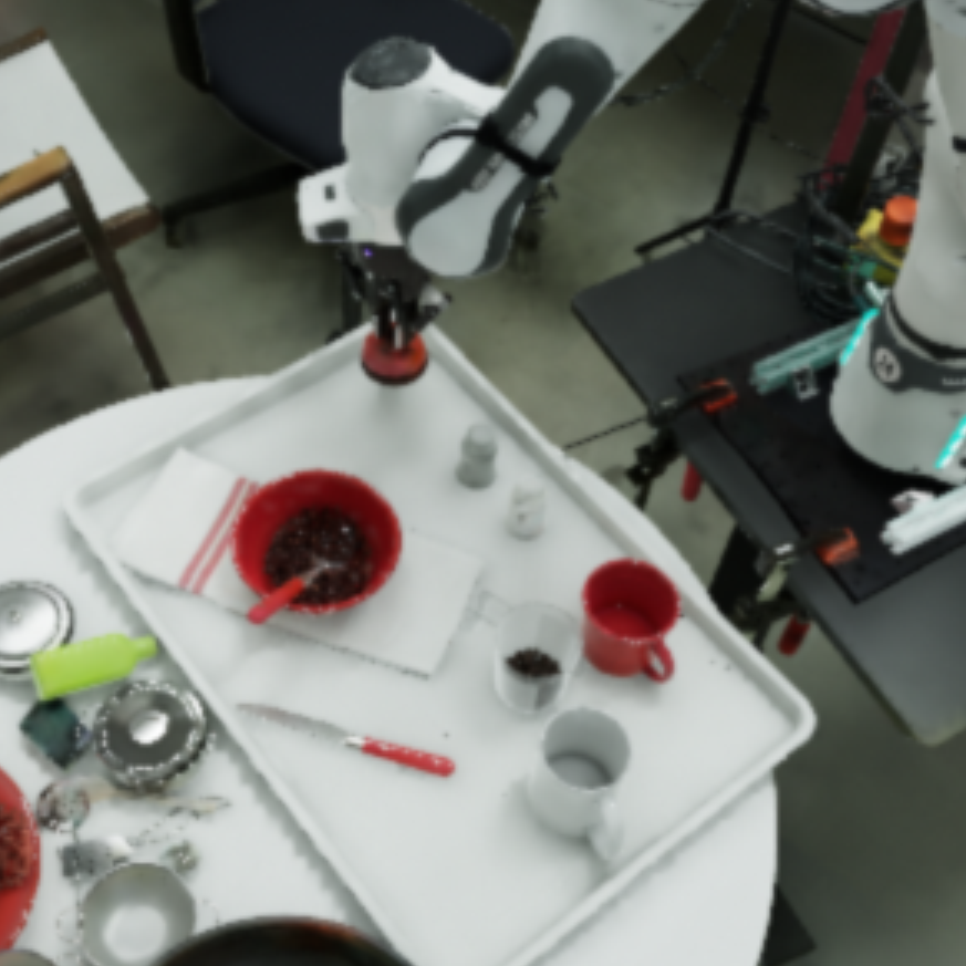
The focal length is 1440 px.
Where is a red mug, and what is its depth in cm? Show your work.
Location: (619, 629)
Edge pixels: (622, 676), (635, 561)
Size in pixels = sqrt((635 - 622)**2 + (676 - 561)**2) = 116 px
Actual size ~ 11.0 cm
Depth = focal length * actual size / size in pixels = 1440 * 11.0 / 116 = 136.6 cm
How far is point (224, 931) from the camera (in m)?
1.170
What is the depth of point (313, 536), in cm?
144.4
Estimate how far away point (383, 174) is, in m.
1.252
